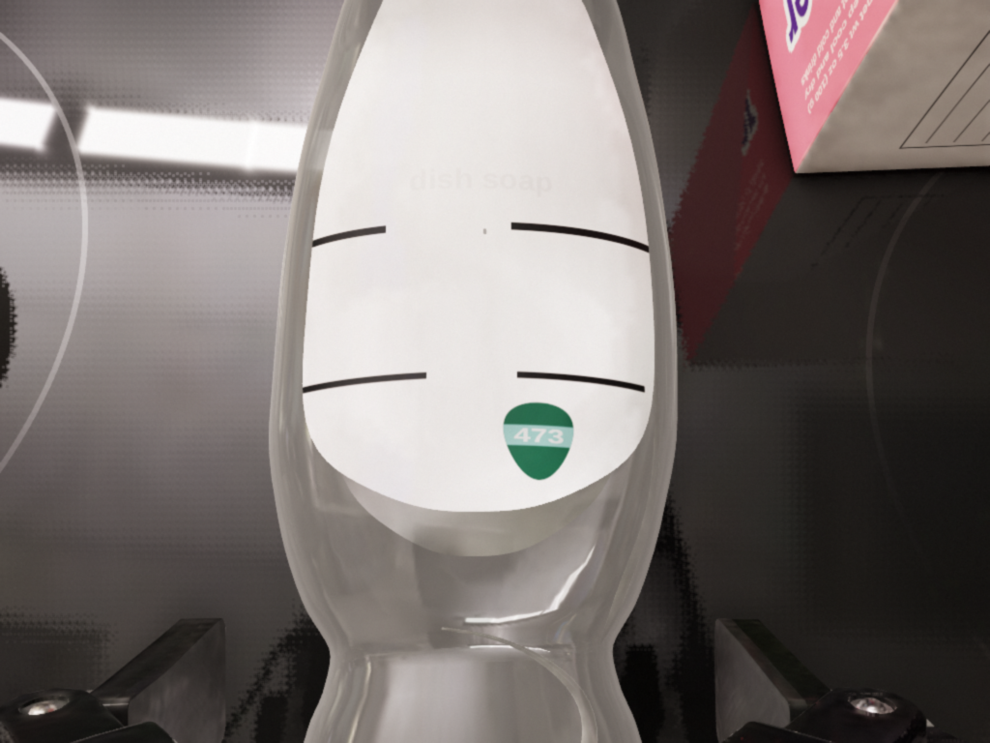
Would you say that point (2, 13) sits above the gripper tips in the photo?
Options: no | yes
yes

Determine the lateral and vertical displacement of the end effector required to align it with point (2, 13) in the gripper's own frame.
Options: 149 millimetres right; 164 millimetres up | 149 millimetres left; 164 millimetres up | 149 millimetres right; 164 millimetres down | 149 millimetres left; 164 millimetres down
149 millimetres left; 164 millimetres up

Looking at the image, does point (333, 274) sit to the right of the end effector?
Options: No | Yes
No

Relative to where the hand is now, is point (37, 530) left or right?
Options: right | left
left

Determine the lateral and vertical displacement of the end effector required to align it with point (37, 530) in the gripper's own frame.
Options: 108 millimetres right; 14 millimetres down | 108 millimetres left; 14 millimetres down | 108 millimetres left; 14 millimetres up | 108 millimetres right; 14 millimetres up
108 millimetres left; 14 millimetres up

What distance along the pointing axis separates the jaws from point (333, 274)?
15 millimetres

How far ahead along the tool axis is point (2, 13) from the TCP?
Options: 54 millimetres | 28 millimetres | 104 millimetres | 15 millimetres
104 millimetres

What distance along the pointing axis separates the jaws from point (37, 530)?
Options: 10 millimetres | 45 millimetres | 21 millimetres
45 millimetres

